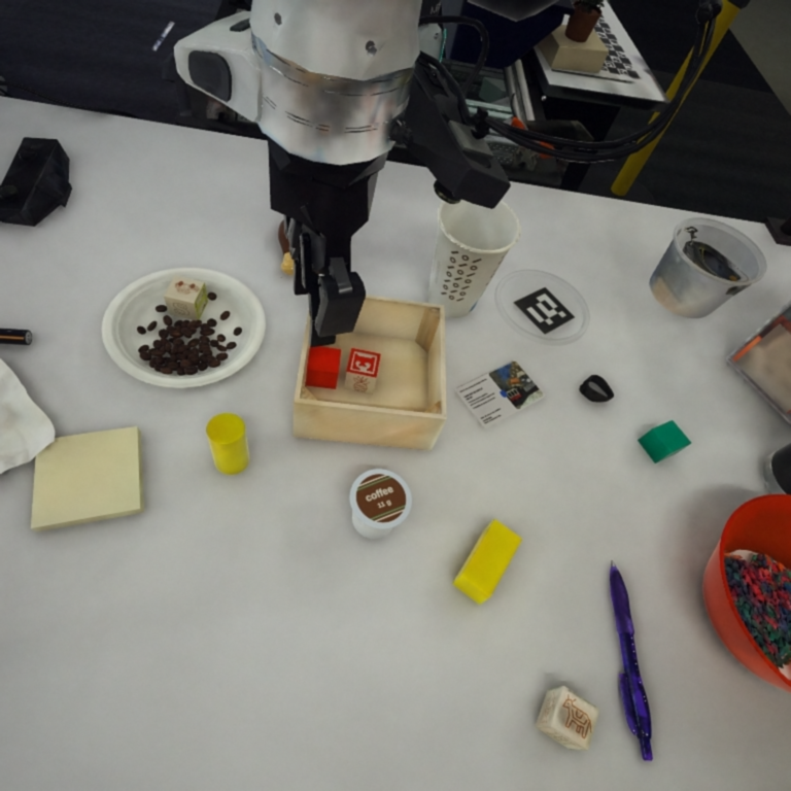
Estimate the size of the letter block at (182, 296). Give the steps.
Actual size ≈ 4.4 cm
Edges: (164, 292), (206, 303)
Size in pixels = √((206 − 164)² + (303 − 292)²) = 43 px
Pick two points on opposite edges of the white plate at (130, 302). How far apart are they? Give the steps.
Actual size ≈ 15.0 cm
Edges: (102, 328), (265, 328)
Size in pixels = 265 − 102 = 163 px
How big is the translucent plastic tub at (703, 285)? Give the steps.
Actual size ≈ 12.4 cm
Edges: (687, 318), (731, 226)
Size in pixels = √((731 − 687)² + (318 − 226)²) = 102 px
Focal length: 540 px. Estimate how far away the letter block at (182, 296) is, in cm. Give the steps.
Distance = focal length × actual size ÷ size in pixels = 540 × 4.4 ÷ 43 = 55.3 cm
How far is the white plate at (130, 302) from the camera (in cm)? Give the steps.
Distance = focal length × actual size ÷ size in pixels = 540 × 15.0 ÷ 163 = 49.7 cm
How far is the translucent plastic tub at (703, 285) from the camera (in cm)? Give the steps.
Distance = focal length × actual size ÷ size in pixels = 540 × 12.4 ÷ 102 = 65.6 cm
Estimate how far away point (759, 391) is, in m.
0.62
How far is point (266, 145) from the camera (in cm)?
72.3
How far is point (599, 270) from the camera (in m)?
0.70
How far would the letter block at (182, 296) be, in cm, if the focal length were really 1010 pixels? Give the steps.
Distance = focal length × actual size ÷ size in pixels = 1010 × 4.4 ÷ 43 = 103.3 cm
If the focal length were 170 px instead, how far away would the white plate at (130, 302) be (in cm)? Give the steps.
Distance = focal length × actual size ÷ size in pixels = 170 × 15.0 ÷ 163 = 15.6 cm
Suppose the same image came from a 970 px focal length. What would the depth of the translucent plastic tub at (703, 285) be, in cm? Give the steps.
Distance = focal length × actual size ÷ size in pixels = 970 × 12.4 ÷ 102 = 117.9 cm
